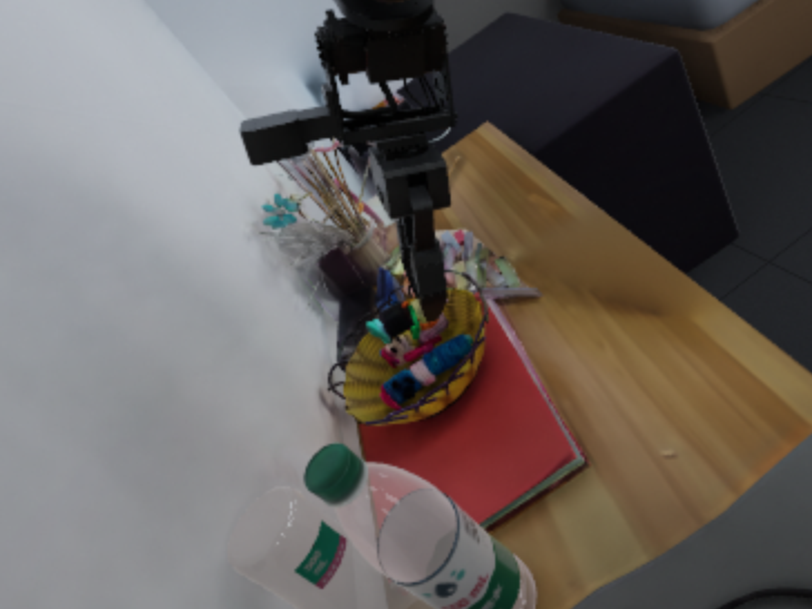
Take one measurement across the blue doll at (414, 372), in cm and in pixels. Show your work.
Physical size ~ 11.7 cm
Endpoints: (381, 399), (461, 334)
Size in the image = sqrt((461 - 381)**2 + (399 - 334)**2) = 103 px
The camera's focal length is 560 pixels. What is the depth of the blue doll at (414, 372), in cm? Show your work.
Distance = focal length * physical size / size in the image = 560 * 11.7 / 103 = 63.6 cm
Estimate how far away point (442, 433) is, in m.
0.60
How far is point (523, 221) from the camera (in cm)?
84.0
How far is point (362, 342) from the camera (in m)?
0.72
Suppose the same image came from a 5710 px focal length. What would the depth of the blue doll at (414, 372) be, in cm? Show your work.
Distance = focal length * physical size / size in the image = 5710 * 11.7 / 103 = 648.6 cm
